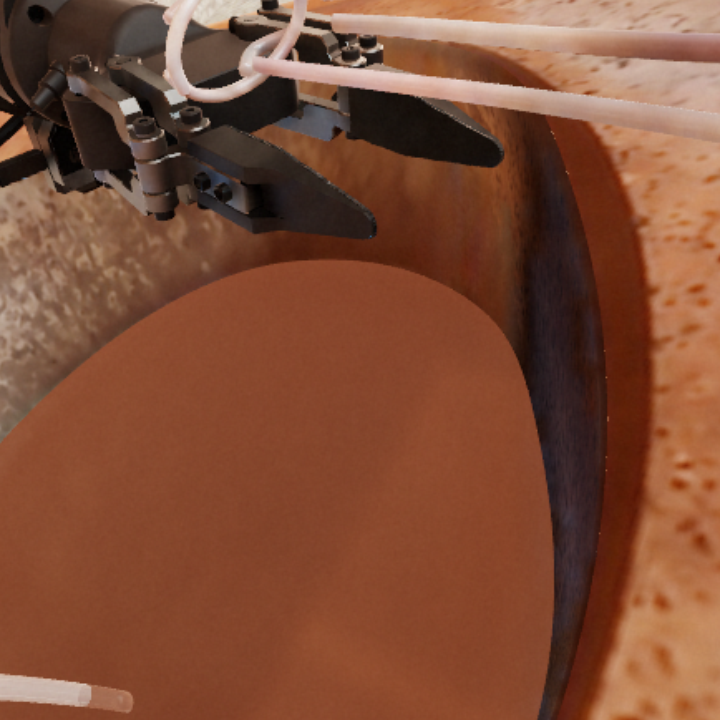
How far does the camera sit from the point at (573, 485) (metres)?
0.227 m
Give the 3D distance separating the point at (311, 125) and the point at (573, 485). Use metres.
0.148 m
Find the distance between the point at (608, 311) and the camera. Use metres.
0.174 m
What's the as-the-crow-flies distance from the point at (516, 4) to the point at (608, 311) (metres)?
0.171 m
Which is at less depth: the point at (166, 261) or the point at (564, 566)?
the point at (564, 566)
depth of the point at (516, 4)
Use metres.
0.285 m
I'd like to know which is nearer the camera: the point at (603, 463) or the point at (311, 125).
the point at (603, 463)
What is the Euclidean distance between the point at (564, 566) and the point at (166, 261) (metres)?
0.313 m
